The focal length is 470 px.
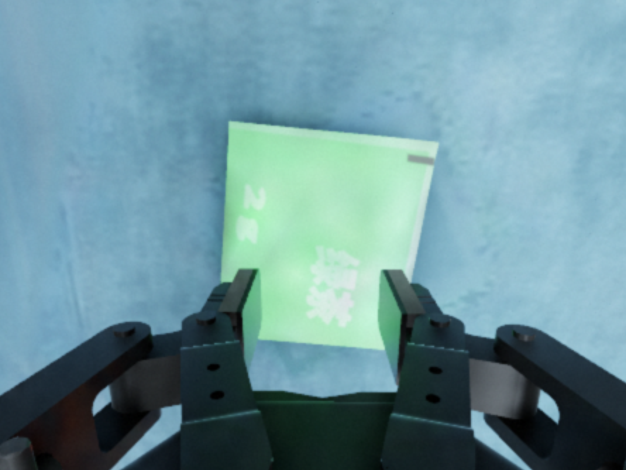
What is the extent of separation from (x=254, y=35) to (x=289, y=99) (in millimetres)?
27

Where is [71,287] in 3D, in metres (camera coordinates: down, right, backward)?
(0.025, -0.114, -0.216)

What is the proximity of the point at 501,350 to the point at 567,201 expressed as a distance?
126 mm

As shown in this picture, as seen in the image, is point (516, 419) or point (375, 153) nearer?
point (516, 419)

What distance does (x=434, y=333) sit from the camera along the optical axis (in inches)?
4.30

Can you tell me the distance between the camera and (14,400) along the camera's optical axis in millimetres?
84

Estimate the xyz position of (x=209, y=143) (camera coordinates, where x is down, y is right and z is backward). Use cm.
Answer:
(-3.8, -4.4, -19.9)

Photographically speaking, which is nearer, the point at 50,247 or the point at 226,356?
the point at 226,356

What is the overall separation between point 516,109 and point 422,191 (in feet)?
0.161

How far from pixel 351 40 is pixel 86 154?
12.0cm

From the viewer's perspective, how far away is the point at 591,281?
0.708 ft

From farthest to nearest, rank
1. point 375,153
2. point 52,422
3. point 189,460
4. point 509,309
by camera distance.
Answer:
point 509,309
point 375,153
point 52,422
point 189,460

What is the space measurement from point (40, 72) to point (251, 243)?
110mm

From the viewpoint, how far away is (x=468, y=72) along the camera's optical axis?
192mm

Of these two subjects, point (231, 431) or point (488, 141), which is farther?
point (488, 141)

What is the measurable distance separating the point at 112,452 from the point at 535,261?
0.618 ft

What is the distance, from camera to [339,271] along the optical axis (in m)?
0.208

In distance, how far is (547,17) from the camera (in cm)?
18.7

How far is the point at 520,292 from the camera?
217 millimetres

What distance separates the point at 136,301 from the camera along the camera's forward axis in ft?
0.715

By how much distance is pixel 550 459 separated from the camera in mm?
94

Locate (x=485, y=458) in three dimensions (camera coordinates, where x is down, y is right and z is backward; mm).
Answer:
(35, 27, -72)

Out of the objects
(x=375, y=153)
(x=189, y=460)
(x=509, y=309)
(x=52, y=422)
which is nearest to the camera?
(x=189, y=460)
